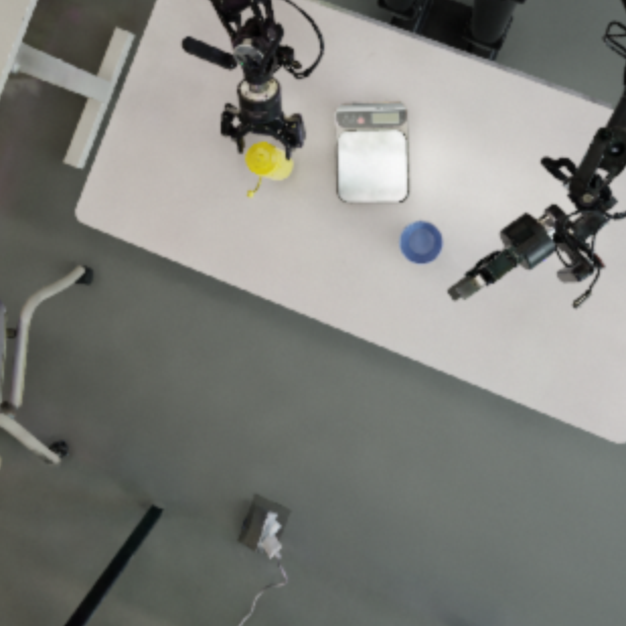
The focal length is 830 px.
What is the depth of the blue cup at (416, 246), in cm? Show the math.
Actual span ≈ 8.5 cm
Edges: (405, 258), (436, 226)
Apparent span = √((436 - 405)² + (258 - 226)²) = 45 px
Distance = focal length · actual span / apparent span = 830 · 8.5 / 45 = 156.8 cm
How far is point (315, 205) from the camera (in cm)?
168.9
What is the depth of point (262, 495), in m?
2.422
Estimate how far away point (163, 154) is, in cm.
173.2
